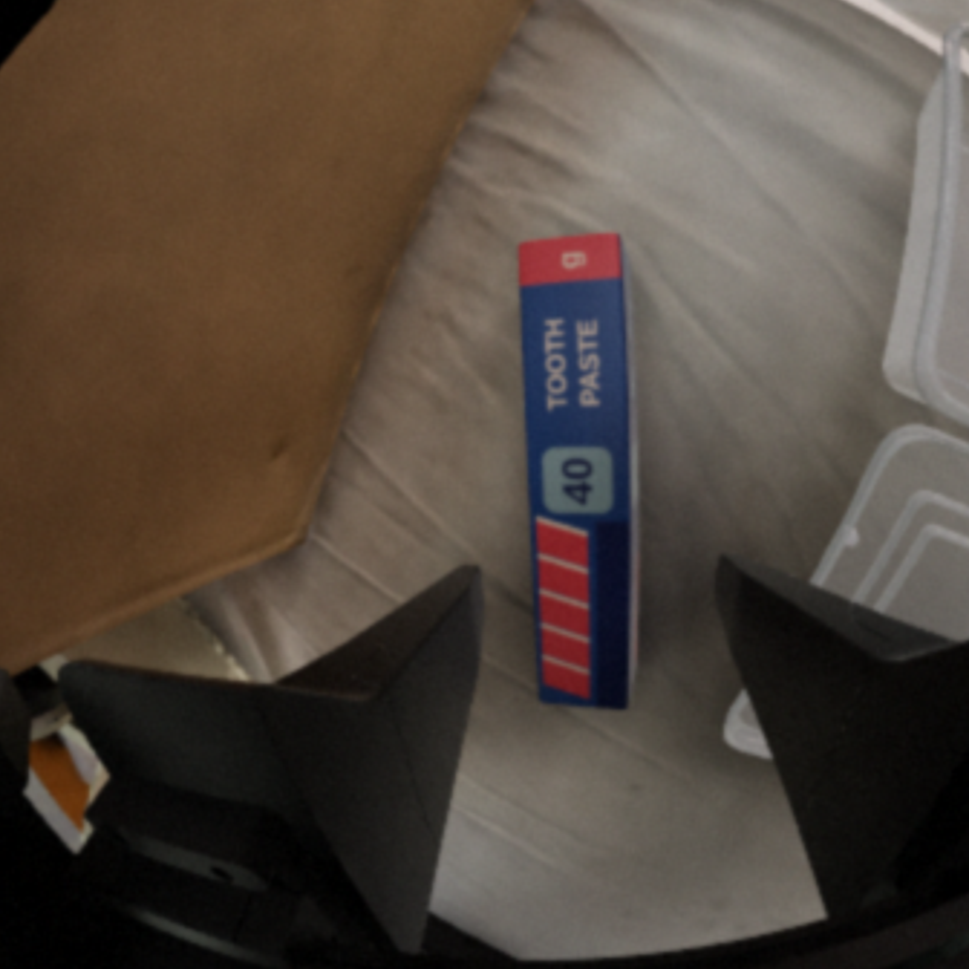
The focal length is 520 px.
To bring the tool in line with the point at <298, 249>, nudge it left.
The fingertips would draw level with the point at <298, 249> after a forward move of 2.3 centimeters.
The in-plane displacement between the gripper axis and the point at <583, 284> amounts to 0.3 centimeters to the left and 6.1 centimeters up.
